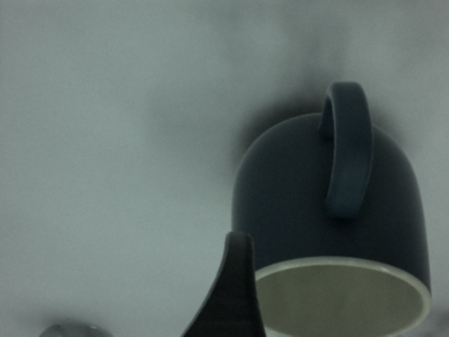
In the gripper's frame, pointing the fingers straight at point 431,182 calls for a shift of 8.5 cm to the right and 3.2 cm down.
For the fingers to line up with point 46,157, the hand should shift 14.4 cm to the left.
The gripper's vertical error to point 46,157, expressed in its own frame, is 2.6 cm down.
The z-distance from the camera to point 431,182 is 23.4 cm.
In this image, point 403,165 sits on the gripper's right.
